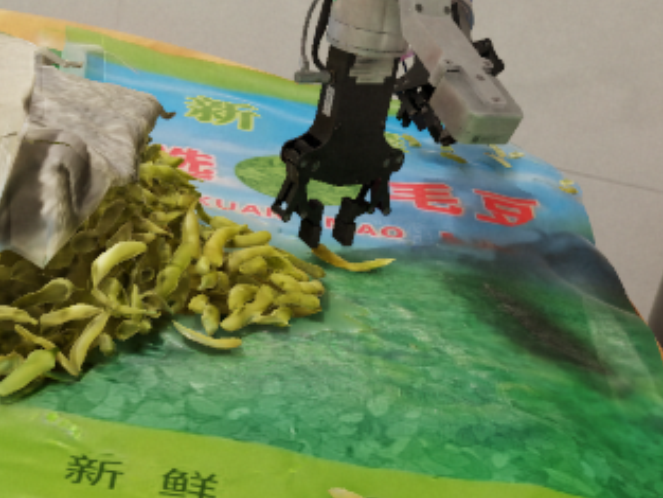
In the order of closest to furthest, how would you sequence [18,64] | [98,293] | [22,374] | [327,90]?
[22,374] → [98,293] → [18,64] → [327,90]

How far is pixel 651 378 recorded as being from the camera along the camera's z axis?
832 mm

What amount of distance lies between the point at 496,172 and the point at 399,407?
1.485 feet

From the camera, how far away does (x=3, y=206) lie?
0.687 metres

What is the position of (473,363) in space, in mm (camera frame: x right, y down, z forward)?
(92, 74, 802)

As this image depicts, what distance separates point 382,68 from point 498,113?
0.455 feet

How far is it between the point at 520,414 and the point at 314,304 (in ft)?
0.496

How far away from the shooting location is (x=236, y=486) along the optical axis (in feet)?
2.064

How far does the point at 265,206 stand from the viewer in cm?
97.5

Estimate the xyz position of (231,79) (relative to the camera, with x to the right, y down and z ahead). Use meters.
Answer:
(-0.102, -0.173, 1.242)

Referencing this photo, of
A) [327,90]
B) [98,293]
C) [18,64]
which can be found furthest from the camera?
[327,90]

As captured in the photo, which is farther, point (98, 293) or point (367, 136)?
point (367, 136)

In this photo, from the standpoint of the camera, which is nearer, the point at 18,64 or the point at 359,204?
the point at 18,64

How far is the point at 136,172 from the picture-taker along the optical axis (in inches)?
30.18

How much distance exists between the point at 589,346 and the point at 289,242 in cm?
23.1

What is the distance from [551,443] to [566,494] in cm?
5.3

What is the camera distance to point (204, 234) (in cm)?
80.6

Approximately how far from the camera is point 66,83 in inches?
32.05

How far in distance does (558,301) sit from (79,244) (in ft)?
1.229

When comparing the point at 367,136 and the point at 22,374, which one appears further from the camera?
the point at 367,136

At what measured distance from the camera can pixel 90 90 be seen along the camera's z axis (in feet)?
2.687

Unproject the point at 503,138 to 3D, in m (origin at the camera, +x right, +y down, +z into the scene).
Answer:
(0.102, -0.066, 0.740)

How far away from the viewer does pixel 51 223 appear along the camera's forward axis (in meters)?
0.687
